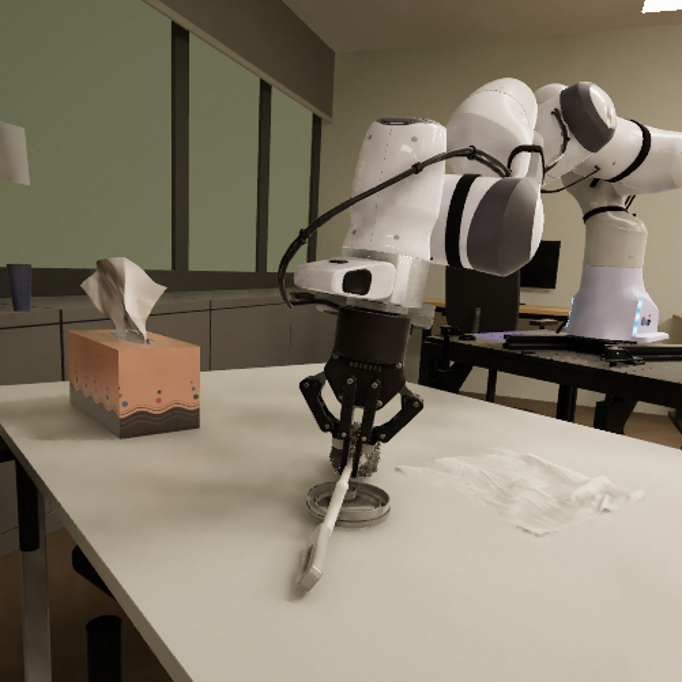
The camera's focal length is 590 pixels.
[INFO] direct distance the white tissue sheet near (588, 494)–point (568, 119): 0.53 m
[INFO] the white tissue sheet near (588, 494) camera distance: 0.64 m
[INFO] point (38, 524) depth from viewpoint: 1.01 m
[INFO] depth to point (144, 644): 1.41 m
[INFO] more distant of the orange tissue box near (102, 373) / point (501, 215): the orange tissue box near (102, 373)
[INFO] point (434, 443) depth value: 0.83 m
